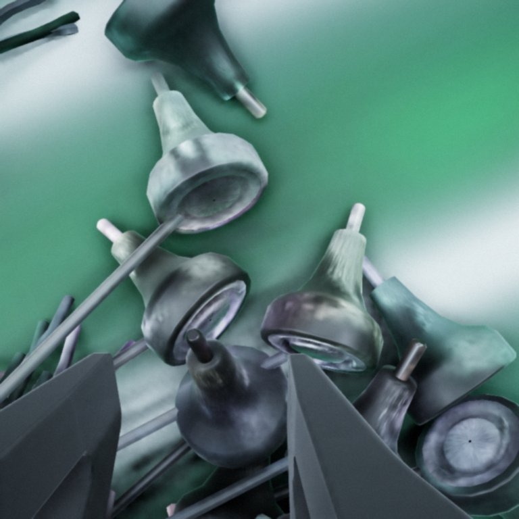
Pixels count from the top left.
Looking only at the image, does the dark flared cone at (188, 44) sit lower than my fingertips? Nope.
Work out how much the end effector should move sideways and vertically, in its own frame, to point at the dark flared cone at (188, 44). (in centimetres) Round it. Shift 1 cm left and 4 cm up.
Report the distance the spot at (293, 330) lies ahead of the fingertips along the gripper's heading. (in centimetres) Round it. That'd be 2 cm.
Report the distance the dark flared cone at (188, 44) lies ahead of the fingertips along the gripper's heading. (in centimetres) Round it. That'd be 6 cm.
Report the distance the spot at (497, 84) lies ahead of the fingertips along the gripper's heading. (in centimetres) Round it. That'd be 7 cm.
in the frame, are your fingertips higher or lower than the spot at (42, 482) The fingertips are higher in the frame.
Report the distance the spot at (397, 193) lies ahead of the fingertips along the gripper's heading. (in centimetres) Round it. That'd be 6 cm.
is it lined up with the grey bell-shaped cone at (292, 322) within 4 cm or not yep
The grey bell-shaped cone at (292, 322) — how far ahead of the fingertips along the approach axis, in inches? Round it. 1 in in the pointing direction.
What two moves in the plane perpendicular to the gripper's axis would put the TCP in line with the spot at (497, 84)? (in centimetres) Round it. It's 7 cm right and 3 cm up.
